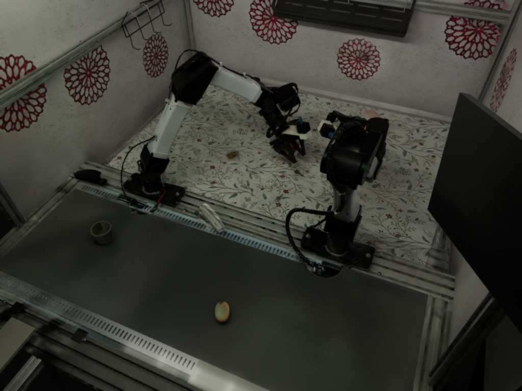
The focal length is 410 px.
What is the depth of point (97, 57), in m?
1.361
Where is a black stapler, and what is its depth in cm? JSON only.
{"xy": [88, 175], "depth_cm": 133.4}
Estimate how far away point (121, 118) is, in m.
1.565
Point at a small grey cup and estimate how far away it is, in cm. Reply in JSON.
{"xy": [102, 234], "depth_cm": 120.5}
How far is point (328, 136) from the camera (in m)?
1.110
